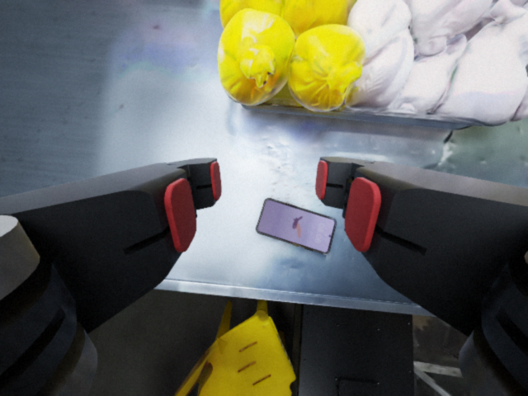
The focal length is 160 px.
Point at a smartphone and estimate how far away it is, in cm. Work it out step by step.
Position in the image: (298, 225)
Edge pixels: (259, 214), (333, 237)
Size in pixels = √((333 - 259)² + (237 - 214)²) = 77 px
Actual size ≈ 16.6 cm
Depth = focal length · actual size / size in pixels = 160 · 16.6 / 77 = 34.5 cm
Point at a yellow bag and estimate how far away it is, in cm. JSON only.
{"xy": [255, 39], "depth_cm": 19.4}
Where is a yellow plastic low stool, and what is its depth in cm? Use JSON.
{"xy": [221, 359], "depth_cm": 75.3}
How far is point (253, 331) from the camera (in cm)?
76.9
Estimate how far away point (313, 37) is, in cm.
21.9
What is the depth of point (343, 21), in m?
0.272
